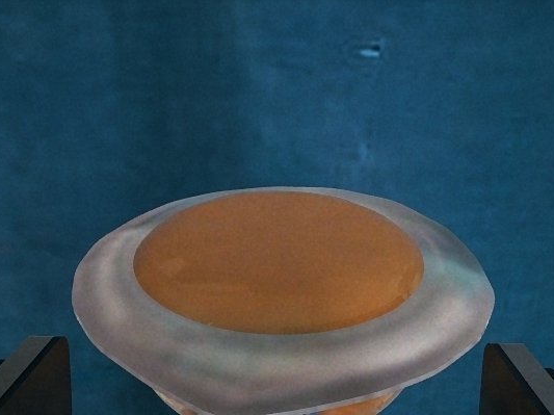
1. My camera shows the surface at x=290, y=233; should I move up or down in this frame to point straight at it?
Move the hand up.
2. gripper pushed 14 centimeters where it points... still short of the surface at x=528, y=292?
yes
3. Gripper needs to face the surface at x=143, y=88. What's the shift across and up/down?
You'd go 7.0 centimeters to the left and 5.3 centimeters up.
4. Side offset from my fingertips to the surface at x=290, y=233?
Something like 0.3 centimeters to the right.
5. Teleop check — nudging the hand 10 centimeters forward, would it still be short of the surface at x=143, y=88?
yes
6. From the jaws, how far left or right is the surface at x=528, y=292?
Estimate: 13.9 centimeters to the right.
7. From the tips of the fingers, how far forward along the approach axis is the surface at x=290, y=233?
Roughly 1.1 centimeters ahead of the tips.
